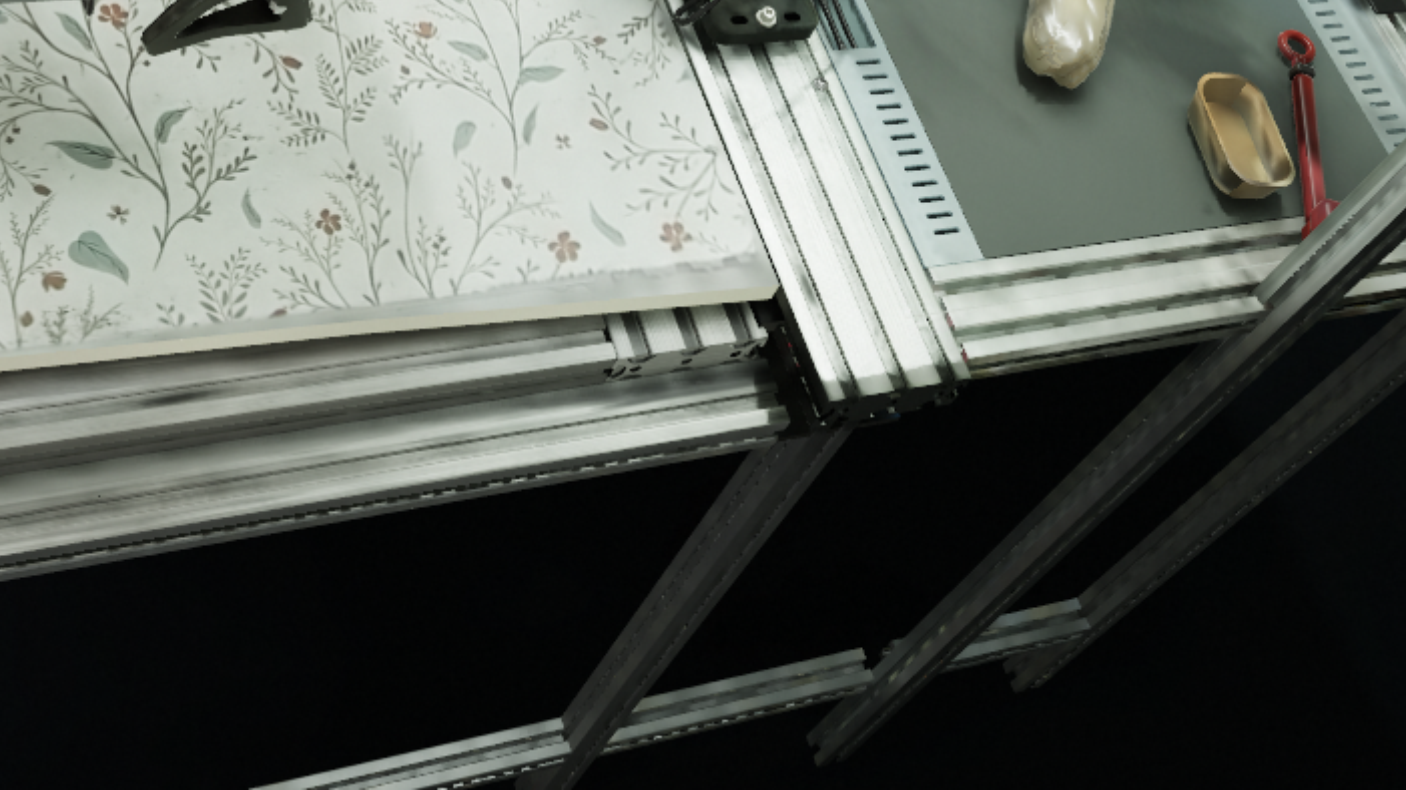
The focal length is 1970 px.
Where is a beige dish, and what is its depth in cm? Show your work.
Location: (1232, 133)
Opposite edges: (1211, 74), (1263, 196)
Size in pixels = sqrt((1263 - 1211)^2 + (196 - 74)^2) = 133 px
Physical size ≈ 8.5 cm
Distance from the camera = focal length * physical size / size in pixels = 1970 * 8.5 / 133 = 125.9 cm
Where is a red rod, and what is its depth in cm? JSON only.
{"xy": [1316, 201], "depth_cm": 121.3}
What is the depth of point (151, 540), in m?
0.94
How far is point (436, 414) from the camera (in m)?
1.00
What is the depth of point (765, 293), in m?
1.07
